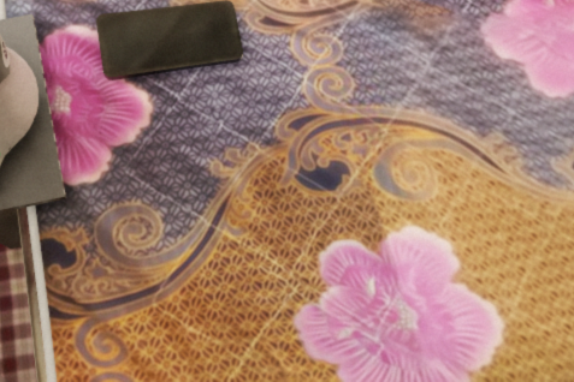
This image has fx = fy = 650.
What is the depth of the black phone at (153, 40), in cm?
79.4
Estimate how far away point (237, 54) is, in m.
0.794
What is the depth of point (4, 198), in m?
0.733
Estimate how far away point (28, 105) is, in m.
0.716
